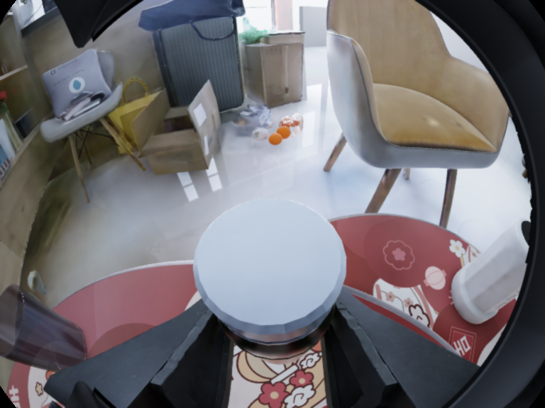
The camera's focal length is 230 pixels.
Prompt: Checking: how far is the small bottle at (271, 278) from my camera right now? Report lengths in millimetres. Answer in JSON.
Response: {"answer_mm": 41}

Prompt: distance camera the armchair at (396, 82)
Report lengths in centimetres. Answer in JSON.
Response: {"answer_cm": 64.1}

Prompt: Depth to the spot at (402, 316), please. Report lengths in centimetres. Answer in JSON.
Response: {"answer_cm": 17.1}

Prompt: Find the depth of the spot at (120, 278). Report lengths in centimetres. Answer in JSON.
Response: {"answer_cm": 20.5}

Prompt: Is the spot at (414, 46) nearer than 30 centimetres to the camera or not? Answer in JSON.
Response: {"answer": false}

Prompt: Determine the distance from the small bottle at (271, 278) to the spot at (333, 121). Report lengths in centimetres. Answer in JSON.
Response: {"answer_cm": 133.9}

